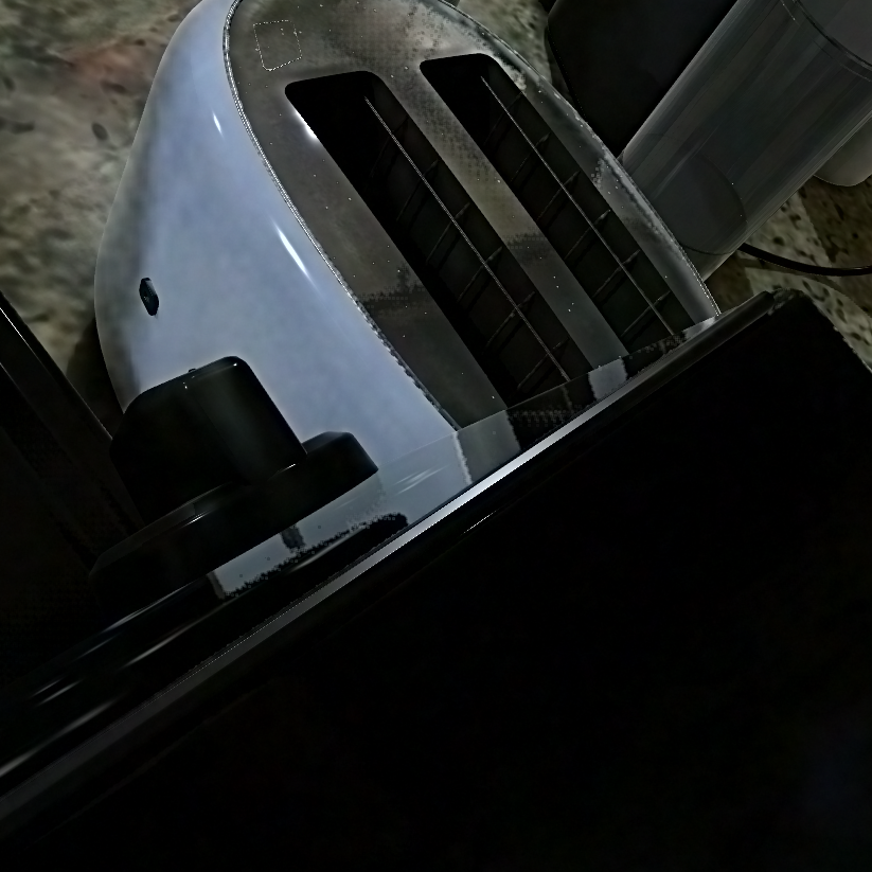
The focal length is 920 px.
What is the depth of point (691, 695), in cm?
9.5
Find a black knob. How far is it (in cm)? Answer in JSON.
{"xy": [189, 464], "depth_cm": 13.1}
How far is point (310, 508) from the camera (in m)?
0.125
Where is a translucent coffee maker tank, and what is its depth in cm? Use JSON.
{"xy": [707, 143], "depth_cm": 47.0}
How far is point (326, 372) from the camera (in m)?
0.279
